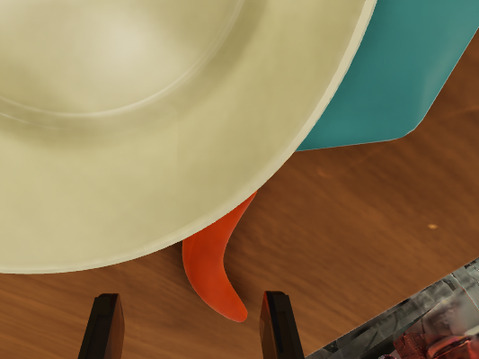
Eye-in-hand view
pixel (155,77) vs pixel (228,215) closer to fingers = pixel (228,215)
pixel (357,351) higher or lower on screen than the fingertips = lower
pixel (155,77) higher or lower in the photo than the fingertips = higher
